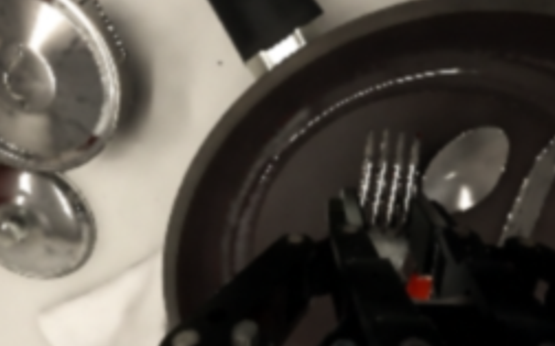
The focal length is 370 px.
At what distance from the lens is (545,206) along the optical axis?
224 millimetres

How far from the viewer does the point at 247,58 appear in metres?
0.179

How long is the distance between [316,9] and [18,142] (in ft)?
0.571

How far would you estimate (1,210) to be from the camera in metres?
0.256

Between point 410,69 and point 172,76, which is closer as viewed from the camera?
point 410,69

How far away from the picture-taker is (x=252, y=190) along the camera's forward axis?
0.238 m

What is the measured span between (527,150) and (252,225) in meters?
0.176

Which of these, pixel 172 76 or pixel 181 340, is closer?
pixel 181 340

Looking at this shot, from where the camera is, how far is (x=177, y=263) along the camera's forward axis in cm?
20.4

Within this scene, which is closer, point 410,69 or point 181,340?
point 181,340

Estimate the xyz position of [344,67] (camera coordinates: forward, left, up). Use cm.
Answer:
(19.5, -3.5, 5.5)

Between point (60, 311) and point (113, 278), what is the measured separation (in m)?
0.050

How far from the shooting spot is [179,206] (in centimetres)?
19.1

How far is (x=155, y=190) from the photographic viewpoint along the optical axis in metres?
0.254

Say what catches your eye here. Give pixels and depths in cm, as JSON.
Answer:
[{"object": "fork", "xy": [399, 247], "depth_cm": 15.5}, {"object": "silver lid", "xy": [9, 210], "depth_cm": 25.6}, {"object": "round silver cookware", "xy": [56, 71], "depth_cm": 19.5}]

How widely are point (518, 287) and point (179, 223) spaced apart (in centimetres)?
15.3

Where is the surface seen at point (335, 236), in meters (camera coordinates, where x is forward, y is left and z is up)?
(0.119, -0.019, -0.021)

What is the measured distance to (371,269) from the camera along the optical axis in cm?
9.4
